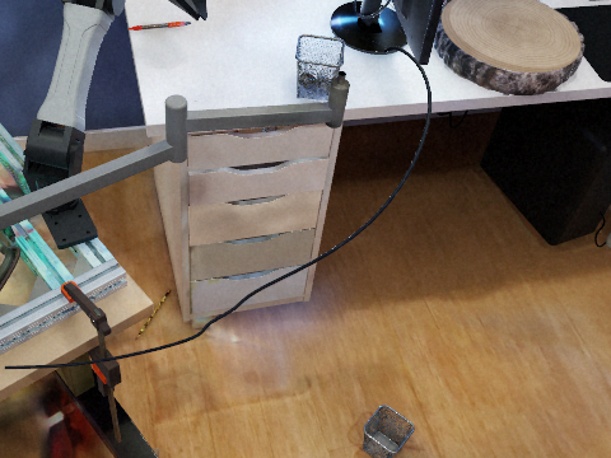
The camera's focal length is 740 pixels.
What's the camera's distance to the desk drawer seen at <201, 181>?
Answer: 1.64 m
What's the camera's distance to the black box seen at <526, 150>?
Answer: 2.37 m
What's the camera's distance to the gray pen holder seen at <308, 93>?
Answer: 1.57 m
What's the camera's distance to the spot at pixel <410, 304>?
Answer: 2.18 m
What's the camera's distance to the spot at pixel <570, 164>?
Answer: 2.21 m
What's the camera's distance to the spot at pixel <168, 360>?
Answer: 1.97 m
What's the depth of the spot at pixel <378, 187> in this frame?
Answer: 2.49 m
